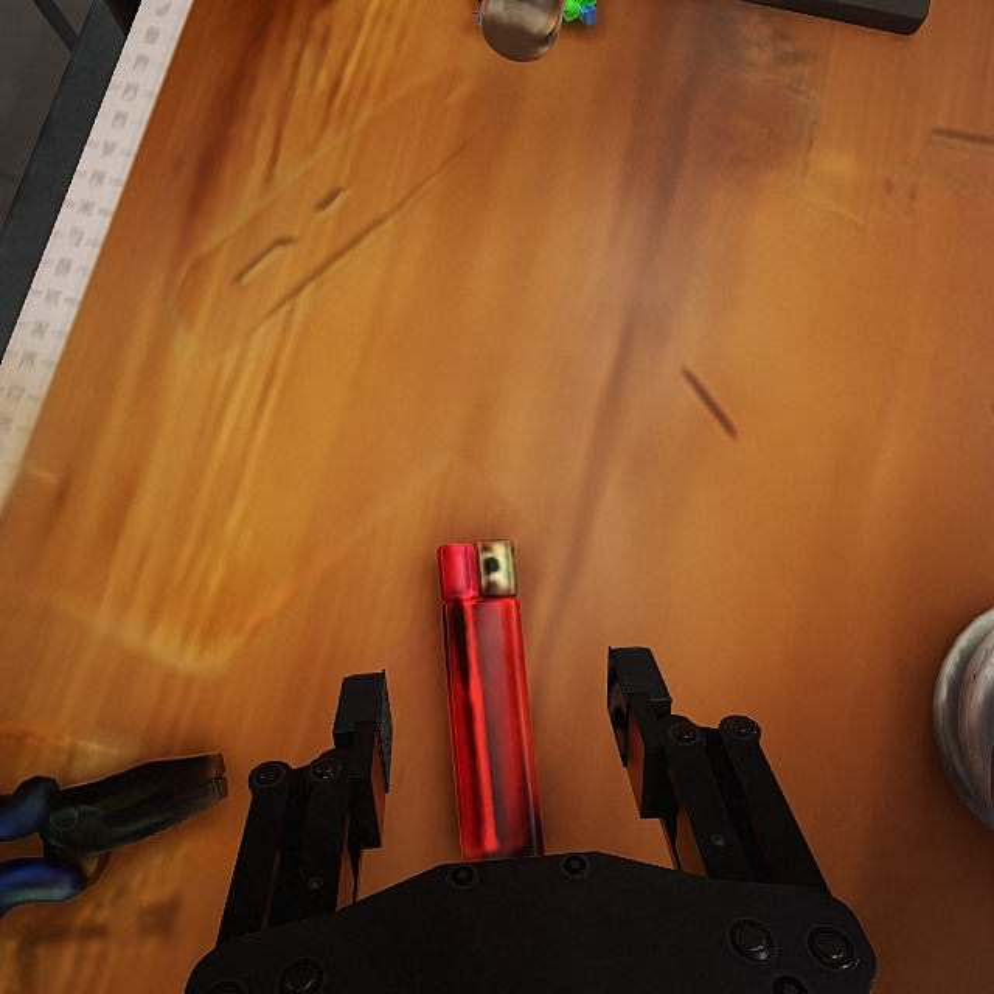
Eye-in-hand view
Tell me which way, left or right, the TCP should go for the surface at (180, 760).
left
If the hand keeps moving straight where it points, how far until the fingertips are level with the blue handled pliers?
about 16 mm
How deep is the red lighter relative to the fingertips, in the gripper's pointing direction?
about 23 mm
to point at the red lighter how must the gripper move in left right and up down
left: 3 mm and down: 29 mm
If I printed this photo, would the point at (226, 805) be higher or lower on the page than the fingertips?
lower
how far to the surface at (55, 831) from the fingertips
about 119 mm
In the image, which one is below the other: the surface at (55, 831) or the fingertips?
the surface at (55, 831)
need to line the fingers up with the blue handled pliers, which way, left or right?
left
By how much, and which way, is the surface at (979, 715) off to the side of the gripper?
right: 118 mm
